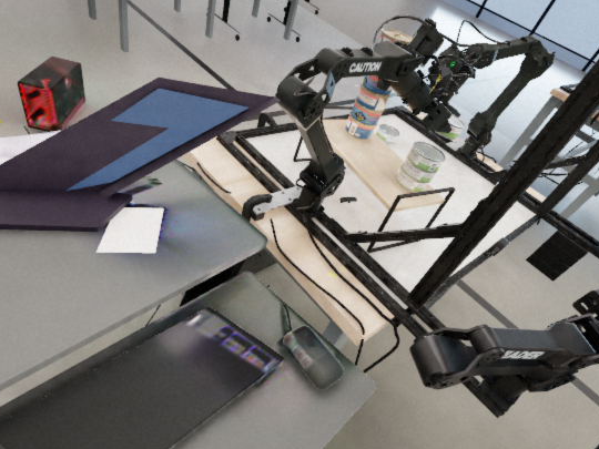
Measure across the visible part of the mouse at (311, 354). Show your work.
Actual size ≈ 11.3 cm
Opposite edges: (292, 330), (334, 383)
Apparent size = √((334 − 292)² + (383 − 330)²) = 68 px
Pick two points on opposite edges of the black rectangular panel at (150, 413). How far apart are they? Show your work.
Actual size ≈ 15.7 cm
Opposite edges: (109, 361), (175, 445)
Apparent size = √((175 − 109)² + (445 − 361)²) = 107 px
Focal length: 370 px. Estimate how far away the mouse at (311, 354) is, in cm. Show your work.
Distance = focal length × actual size / apparent size = 370 × 11.3 / 68 = 61.5 cm
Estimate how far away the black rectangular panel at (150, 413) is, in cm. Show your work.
Distance = focal length × actual size / apparent size = 370 × 15.7 / 107 = 54.3 cm
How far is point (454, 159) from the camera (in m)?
1.513
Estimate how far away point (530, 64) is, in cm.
127.2
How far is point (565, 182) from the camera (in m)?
1.293
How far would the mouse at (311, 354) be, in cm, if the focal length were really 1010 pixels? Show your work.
Distance = focal length × actual size / apparent size = 1010 × 11.3 / 68 = 167.8 cm
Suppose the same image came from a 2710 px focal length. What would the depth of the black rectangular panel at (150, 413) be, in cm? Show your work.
Distance = focal length × actual size / apparent size = 2710 × 15.7 / 107 = 397.6 cm
